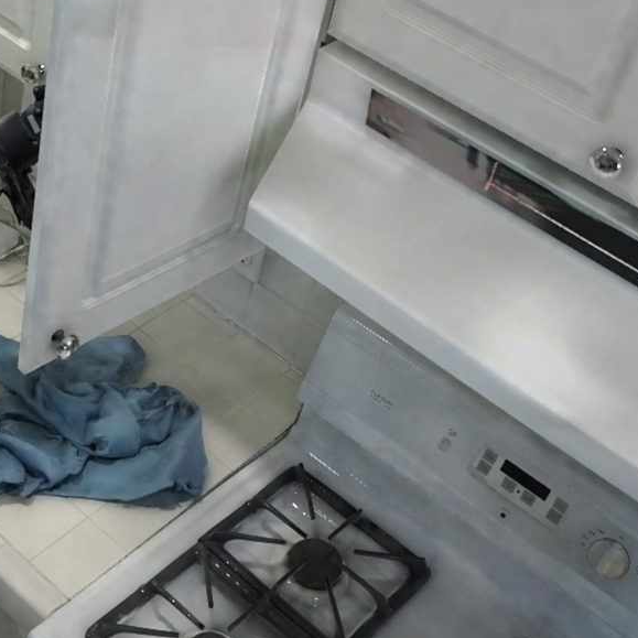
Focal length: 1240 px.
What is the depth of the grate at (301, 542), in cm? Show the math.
Physical size: about 26.0 cm
Endpoints: (249, 499), (392, 618)
Size in the image = sqrt((392 - 249)^2 + (618 - 499)^2) = 186 px
Distance from the camera = focal length * physical size / size in the image = 1240 * 26.0 / 186 = 173.3 cm
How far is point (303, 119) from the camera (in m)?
1.36
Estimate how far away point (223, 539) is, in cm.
174.1
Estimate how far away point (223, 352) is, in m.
2.04
